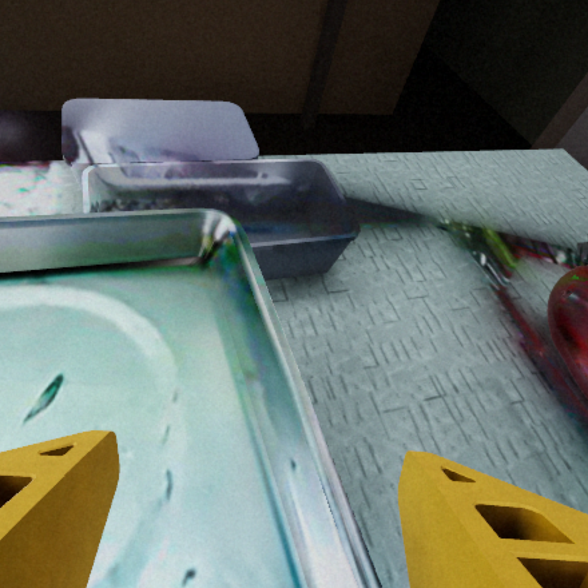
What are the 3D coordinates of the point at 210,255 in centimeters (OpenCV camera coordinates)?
(-4.6, -2.1, 21.9)

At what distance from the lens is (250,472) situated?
162mm

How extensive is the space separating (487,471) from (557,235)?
423 mm

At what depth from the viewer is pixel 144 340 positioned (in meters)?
0.19

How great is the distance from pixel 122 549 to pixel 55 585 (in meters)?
0.09

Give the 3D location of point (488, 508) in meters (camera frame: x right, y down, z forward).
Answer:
(0.032, 0.035, 0.069)

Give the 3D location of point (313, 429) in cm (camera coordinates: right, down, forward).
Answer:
(0.7, 5.2, 15.7)

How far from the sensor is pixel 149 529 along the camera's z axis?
14.3 centimetres

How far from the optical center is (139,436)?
0.16 metres

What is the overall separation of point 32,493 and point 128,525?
100 mm

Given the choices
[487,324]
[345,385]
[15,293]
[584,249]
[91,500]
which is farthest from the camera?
[584,249]

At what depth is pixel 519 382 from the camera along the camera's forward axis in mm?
452

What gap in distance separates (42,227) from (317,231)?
0.35 meters

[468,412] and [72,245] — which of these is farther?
[468,412]

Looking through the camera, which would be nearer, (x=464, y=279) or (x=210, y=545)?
(x=210, y=545)

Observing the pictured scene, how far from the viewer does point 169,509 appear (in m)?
0.15

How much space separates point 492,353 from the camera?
469 mm

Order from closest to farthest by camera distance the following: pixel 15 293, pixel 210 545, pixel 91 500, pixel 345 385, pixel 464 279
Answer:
pixel 91 500 → pixel 210 545 → pixel 15 293 → pixel 345 385 → pixel 464 279

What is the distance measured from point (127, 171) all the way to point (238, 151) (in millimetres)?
131

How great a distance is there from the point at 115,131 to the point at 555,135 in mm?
920

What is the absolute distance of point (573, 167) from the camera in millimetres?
784

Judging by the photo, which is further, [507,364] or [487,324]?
[487,324]

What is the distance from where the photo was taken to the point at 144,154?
446mm
